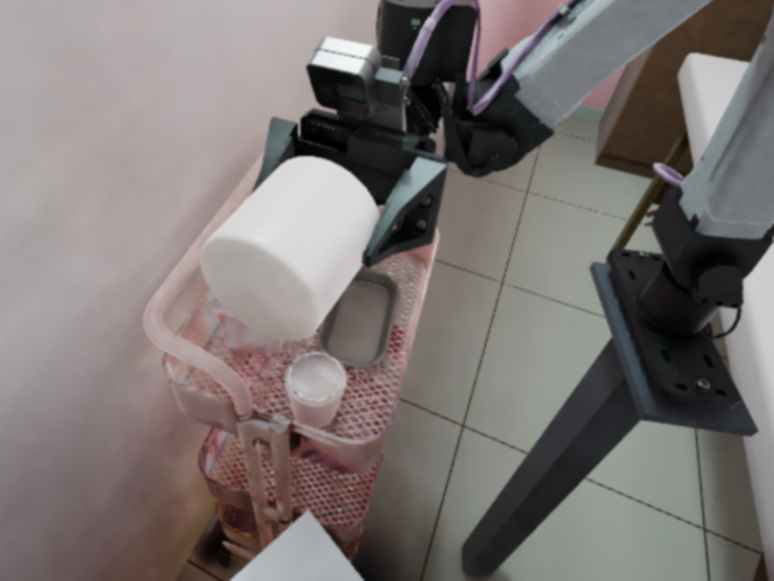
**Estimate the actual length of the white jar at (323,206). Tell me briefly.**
My estimate is 11.1 centimetres.

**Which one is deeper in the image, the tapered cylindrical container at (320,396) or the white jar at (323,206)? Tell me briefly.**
The farther one is the tapered cylindrical container.

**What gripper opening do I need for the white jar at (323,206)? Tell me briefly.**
Somewhere near 7.6 centimetres.

